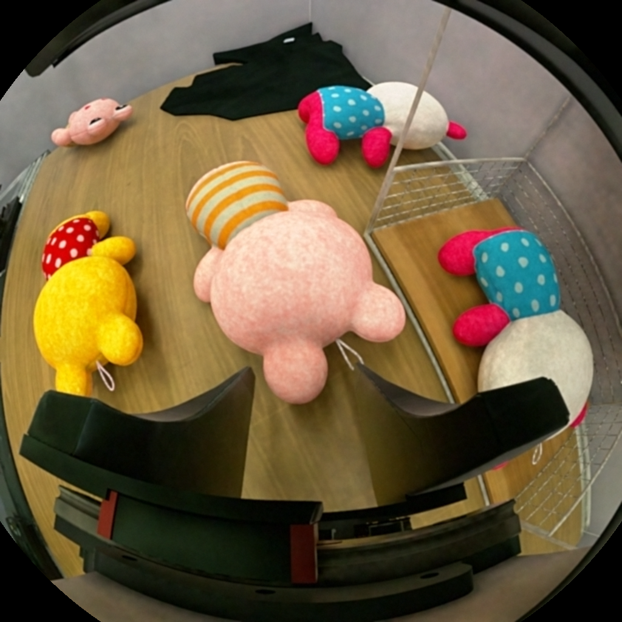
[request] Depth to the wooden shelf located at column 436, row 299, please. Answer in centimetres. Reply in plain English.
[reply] Close to 19.4 cm.
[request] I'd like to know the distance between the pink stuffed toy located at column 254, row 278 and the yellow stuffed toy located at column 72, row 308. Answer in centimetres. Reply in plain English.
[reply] Roughly 13.8 cm.
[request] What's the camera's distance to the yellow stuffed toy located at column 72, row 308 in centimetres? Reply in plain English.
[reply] 12.6 cm, roughly.
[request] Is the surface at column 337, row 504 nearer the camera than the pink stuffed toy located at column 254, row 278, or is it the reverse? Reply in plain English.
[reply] The pink stuffed toy located at column 254, row 278 is the nearer one.
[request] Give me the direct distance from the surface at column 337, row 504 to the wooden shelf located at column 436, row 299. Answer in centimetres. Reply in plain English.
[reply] approx 18.3 cm
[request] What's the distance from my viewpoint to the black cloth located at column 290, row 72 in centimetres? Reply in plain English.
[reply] Maybe 32.4 cm.
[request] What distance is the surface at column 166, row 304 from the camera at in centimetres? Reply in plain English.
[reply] The depth is 20.7 cm.
